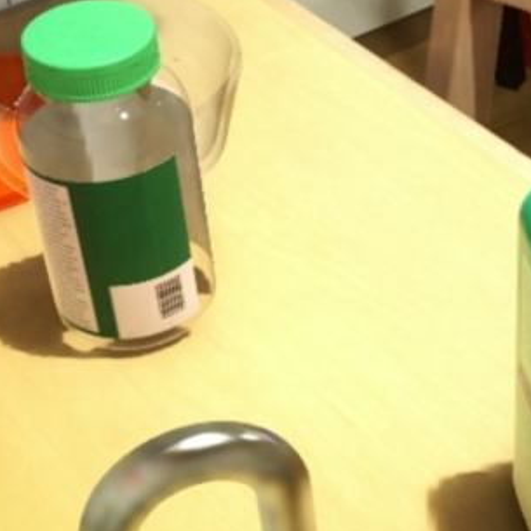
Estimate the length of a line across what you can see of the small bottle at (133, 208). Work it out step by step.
True span ~ 7.8 cm
Endpoints: (36, 224), (205, 197)
Apparent span = sqrt((205 - 36)**2 + (224 - 197)**2) = 171 px
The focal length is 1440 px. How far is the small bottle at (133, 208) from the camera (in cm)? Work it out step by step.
Depth = focal length * true span / apparent span = 1440 * 7.8 / 171 = 65.7 cm
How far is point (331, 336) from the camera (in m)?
0.695
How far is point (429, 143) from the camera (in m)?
0.819
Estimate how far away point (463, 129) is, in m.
0.828
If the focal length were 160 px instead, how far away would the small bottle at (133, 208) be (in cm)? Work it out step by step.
Depth = focal length * true span / apparent span = 160 * 7.8 / 171 = 7.3 cm
